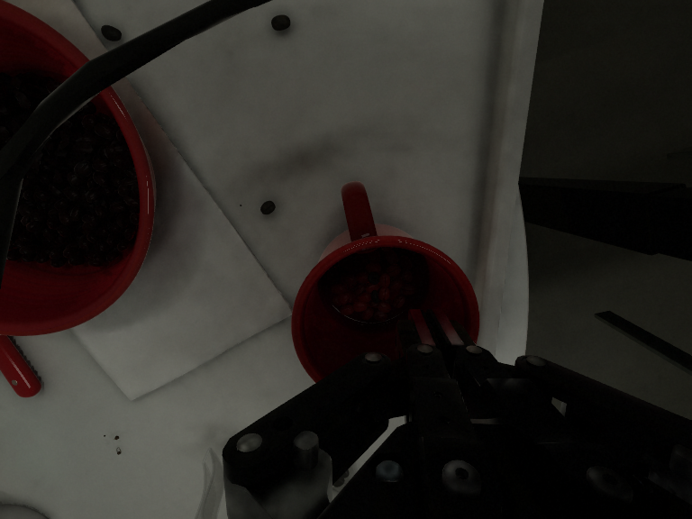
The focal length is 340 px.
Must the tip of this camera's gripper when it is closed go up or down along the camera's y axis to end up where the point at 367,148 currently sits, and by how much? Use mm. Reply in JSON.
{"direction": "up", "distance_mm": 105}

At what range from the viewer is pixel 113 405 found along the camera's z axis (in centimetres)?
26.6

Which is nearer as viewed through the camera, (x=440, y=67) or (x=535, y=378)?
(x=535, y=378)

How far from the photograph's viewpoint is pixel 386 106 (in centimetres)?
21.2

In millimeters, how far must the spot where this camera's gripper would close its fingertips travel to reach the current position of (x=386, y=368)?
60

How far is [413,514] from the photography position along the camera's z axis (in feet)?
0.205

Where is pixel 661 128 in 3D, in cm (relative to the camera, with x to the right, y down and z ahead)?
(83.6, -34.7, 90.2)

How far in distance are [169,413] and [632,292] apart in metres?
1.246

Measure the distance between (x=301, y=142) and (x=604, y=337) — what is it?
122.1 centimetres

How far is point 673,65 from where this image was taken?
86.4 centimetres

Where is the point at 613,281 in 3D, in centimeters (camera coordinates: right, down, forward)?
(79.2, 6.5, 101.0)

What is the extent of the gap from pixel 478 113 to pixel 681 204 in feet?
1.030

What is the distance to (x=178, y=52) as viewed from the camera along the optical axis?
0.204 metres

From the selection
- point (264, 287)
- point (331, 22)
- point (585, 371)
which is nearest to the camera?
point (331, 22)

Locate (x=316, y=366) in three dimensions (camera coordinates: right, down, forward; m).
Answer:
(-0.015, 0.054, 0.172)

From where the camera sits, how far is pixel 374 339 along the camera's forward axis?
0.234 metres

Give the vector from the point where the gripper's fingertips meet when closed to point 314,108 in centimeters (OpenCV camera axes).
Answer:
(-5.6, -12.7, 4.9)

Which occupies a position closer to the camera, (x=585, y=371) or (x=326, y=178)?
(x=326, y=178)

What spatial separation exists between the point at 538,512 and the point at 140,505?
0.352 meters

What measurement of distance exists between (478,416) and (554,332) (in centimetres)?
114.4

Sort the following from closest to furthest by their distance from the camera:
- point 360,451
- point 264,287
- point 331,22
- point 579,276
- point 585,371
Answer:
1. point 360,451
2. point 331,22
3. point 264,287
4. point 579,276
5. point 585,371

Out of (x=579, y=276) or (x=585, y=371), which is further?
(x=585, y=371)

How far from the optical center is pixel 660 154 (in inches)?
36.19

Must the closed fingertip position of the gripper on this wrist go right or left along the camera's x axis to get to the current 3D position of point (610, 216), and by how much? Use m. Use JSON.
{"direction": "right", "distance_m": 0.324}

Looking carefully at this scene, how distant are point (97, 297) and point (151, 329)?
0.227 ft

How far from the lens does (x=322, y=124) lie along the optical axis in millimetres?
215

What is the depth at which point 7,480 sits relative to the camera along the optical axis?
285 mm
